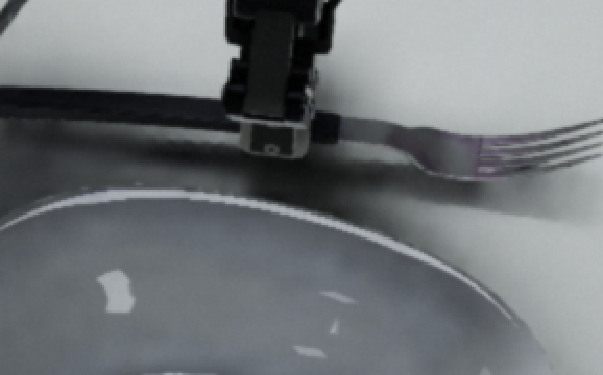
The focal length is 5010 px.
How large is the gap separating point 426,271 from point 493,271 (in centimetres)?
5.3

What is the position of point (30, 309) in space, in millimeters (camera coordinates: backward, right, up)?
(-1549, -84, -38)

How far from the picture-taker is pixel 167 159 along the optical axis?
161.7cm

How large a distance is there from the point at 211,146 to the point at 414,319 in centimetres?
11.2

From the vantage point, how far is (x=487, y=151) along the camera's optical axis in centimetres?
161.0

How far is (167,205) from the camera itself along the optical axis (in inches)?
61.38

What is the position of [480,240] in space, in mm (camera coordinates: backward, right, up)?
(-1602, 57, -17)

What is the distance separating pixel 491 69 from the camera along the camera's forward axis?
1642mm

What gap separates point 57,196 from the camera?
155.7 cm

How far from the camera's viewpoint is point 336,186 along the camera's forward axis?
161.3 cm

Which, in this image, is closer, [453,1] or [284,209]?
[284,209]

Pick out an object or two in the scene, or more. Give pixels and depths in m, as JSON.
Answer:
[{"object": "fork", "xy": [453, 165], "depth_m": 1.606}]

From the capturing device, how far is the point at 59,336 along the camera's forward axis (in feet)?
5.100

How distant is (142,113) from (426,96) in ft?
0.318

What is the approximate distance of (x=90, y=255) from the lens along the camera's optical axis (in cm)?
155.5

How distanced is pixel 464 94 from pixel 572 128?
4.7 cm
